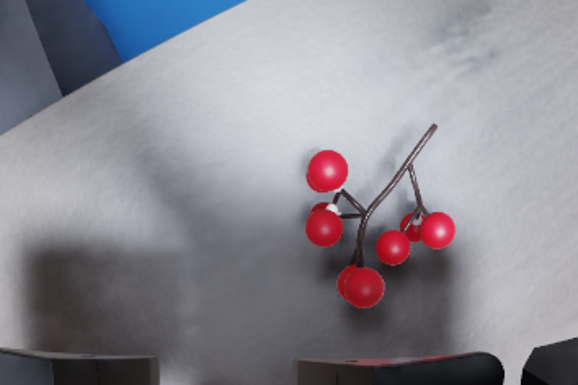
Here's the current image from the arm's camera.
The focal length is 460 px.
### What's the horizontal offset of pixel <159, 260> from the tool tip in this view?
2.8 cm to the left, roughly.

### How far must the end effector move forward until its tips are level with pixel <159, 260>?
About 3.3 cm.

